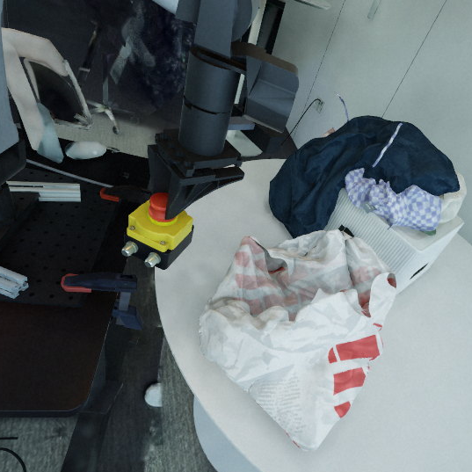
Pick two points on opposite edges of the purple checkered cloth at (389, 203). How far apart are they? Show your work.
Physical size ~ 19.4 cm
Edge pixels: (346, 189), (439, 220)
Size in pixels = sqrt((439 - 346)**2 + (220 - 189)**2) = 98 px
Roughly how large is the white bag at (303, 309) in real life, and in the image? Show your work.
Physical size ~ 29.7 cm
Edge pixels: (253, 397), (347, 234)
Size in pixels = sqrt((347 - 253)**2 + (397 - 234)**2) = 188 px
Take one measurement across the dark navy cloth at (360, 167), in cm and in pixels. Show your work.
Physical size ~ 37.9 cm
Edge pixels: (269, 194), (434, 146)
Size in pixels = sqrt((434 - 269)**2 + (194 - 146)**2) = 172 px
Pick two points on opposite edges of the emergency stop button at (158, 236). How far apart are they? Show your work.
Physical size ~ 8.9 cm
Edge pixels: (132, 211), (178, 255)
Size in pixels = sqrt((178 - 132)**2 + (255 - 211)**2) = 64 px
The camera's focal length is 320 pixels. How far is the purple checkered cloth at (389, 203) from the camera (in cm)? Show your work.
Distance from the camera = focal length * physical size / size in pixels = 320 * 19.4 / 98 = 63.3 cm
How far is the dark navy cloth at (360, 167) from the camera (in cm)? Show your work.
Distance from the camera = focal length * physical size / size in pixels = 320 * 37.9 / 172 = 70.5 cm
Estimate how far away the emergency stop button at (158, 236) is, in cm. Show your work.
Distance from the camera = focal length * physical size / size in pixels = 320 * 8.9 / 64 = 44.5 cm
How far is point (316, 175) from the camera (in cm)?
71.2
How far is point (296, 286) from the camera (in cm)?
58.7
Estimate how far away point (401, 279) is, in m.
0.67
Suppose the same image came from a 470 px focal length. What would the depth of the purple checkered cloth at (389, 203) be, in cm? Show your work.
Distance from the camera = focal length * physical size / size in pixels = 470 * 19.4 / 98 = 93.0 cm
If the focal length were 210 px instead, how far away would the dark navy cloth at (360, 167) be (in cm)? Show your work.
Distance from the camera = focal length * physical size / size in pixels = 210 * 37.9 / 172 = 46.3 cm
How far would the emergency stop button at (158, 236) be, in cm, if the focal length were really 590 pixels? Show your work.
Distance from the camera = focal length * physical size / size in pixels = 590 * 8.9 / 64 = 82.0 cm
